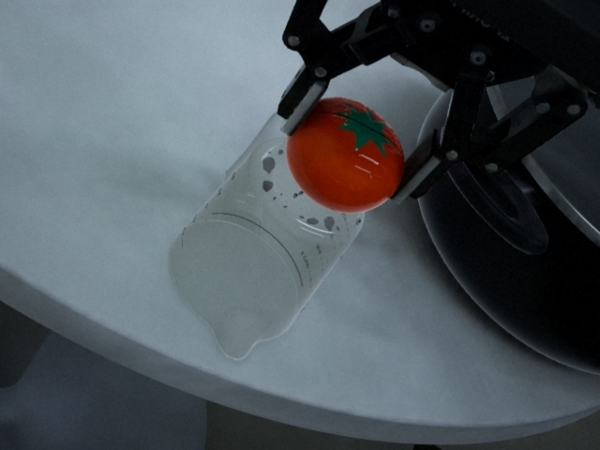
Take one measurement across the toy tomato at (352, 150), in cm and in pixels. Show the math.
True size ~ 5.4 cm
Endpoints: (310, 198), (382, 118)
Size in the image = sqrt((382 - 310)**2 + (198 - 118)**2) = 108 px
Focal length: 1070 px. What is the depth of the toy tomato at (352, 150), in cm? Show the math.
Depth = focal length * true size / size in the image = 1070 * 5.4 / 108 = 53.5 cm
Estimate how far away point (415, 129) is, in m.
0.771
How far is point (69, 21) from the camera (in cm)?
65.9
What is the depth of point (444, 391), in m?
0.620
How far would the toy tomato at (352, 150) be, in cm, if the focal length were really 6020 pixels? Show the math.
Depth = focal length * true size / size in the image = 6020 * 5.4 / 108 = 301.0 cm
